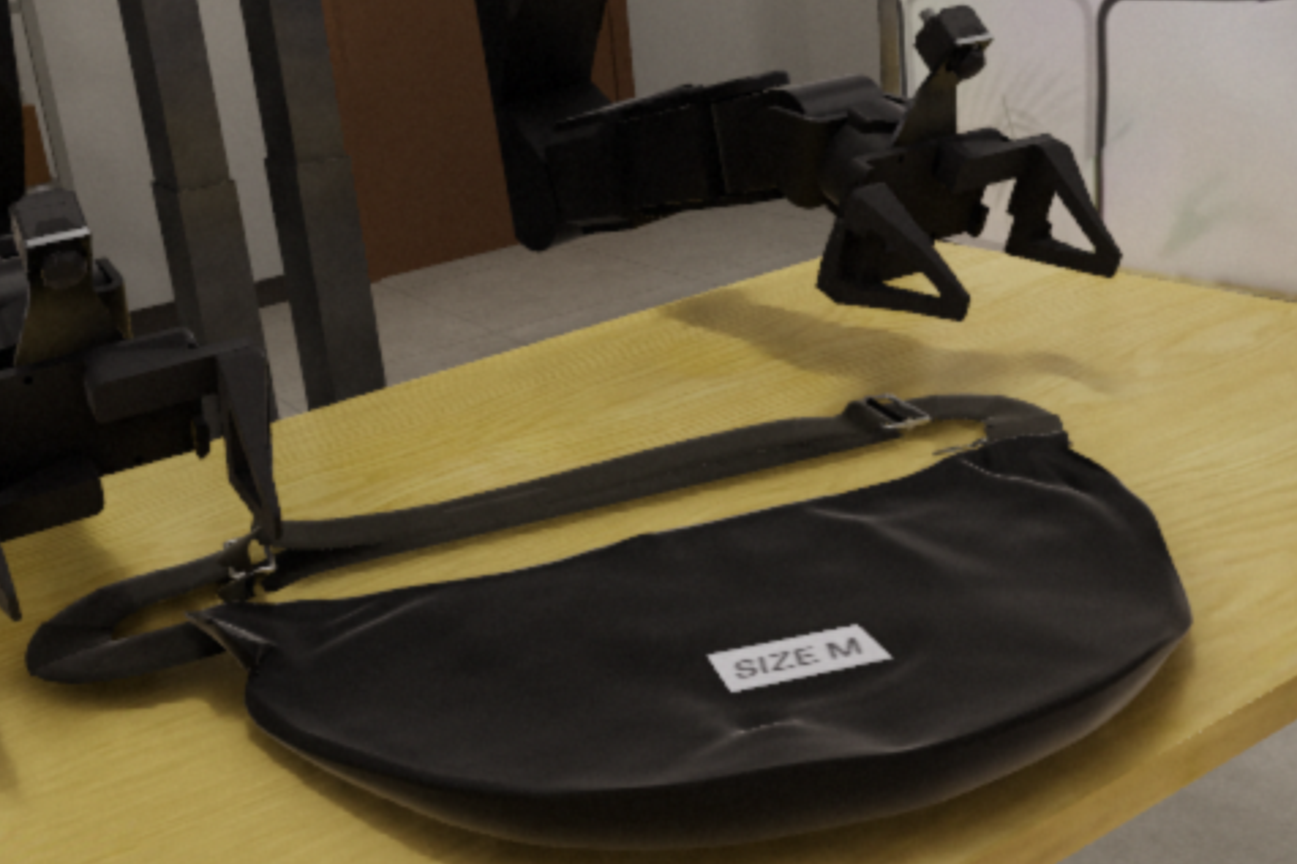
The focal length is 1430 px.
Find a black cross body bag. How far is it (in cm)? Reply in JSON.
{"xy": [638, 647], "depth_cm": 54.1}
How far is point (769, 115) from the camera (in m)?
0.830
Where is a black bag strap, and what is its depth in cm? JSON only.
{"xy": [780, 442], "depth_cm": 74.1}
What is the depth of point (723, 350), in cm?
92.0
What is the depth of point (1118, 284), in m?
0.940
